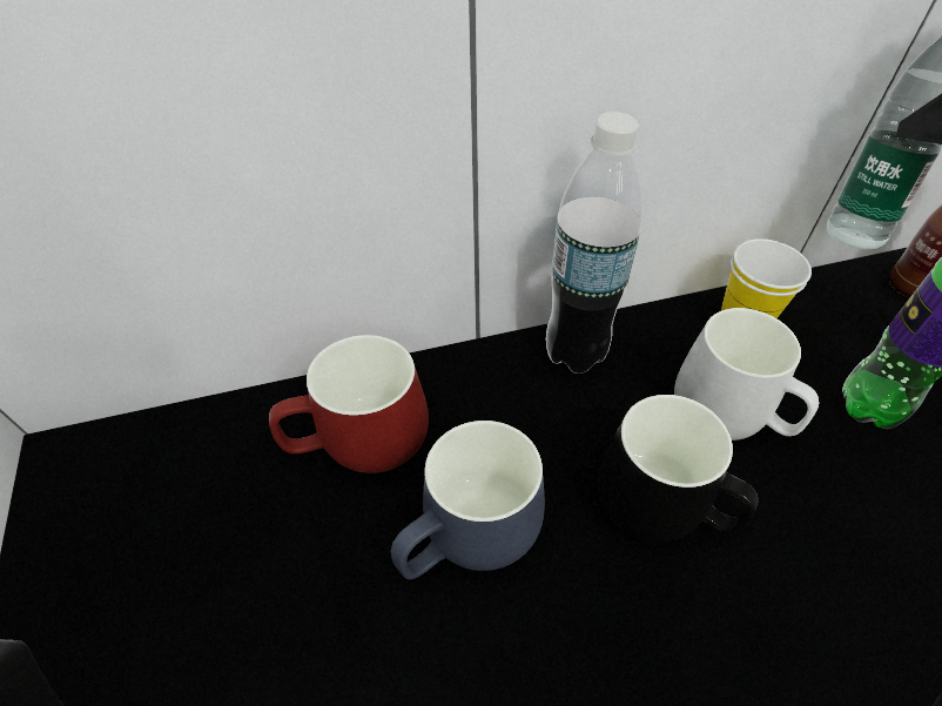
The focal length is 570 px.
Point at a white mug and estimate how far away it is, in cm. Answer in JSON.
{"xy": [761, 358], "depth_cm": 53.6}
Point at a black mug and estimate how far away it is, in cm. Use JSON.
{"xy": [677, 439], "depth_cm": 48.1}
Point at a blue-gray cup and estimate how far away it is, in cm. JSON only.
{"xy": [473, 486], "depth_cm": 47.7}
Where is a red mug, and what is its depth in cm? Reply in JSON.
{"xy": [383, 396], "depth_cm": 52.4}
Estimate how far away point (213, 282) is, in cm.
44.3
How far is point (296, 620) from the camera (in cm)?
40.9
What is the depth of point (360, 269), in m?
0.480
